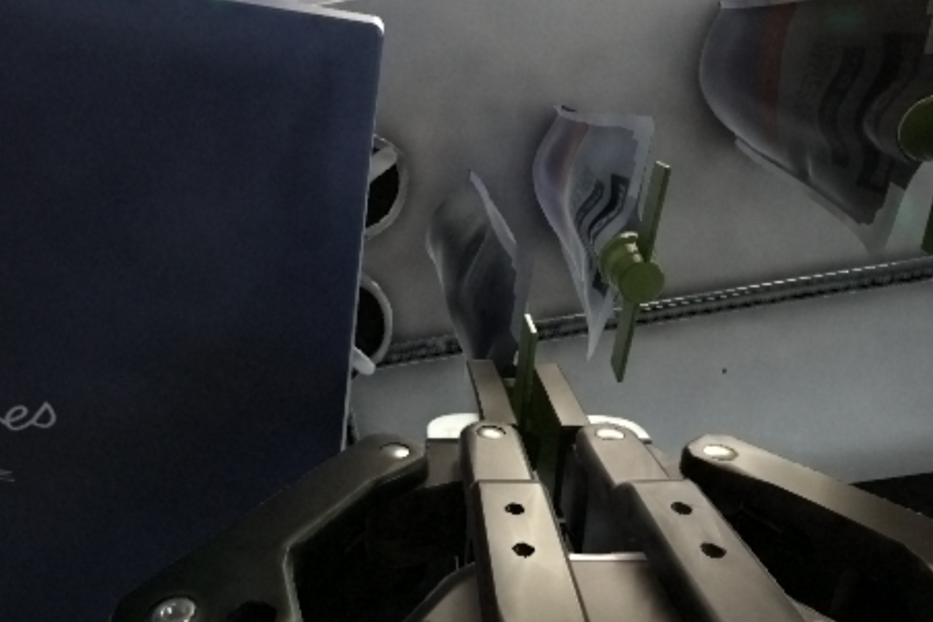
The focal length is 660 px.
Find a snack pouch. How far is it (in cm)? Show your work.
Pixel: (607, 172)
Opposite edges: (591, 357), (604, 114)
Span in pixels = sqrt((604 - 591)^2 + (357 - 114)^2) = 243 px
Actual span ≈ 8.3 cm
Depth = focal length * actual span / span in pixels = 660 * 8.3 / 243 = 22.5 cm
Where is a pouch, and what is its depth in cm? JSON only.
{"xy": [457, 236], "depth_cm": 22.7}
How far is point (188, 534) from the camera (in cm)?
22.0
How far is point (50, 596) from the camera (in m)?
0.24
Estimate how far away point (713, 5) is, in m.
0.27
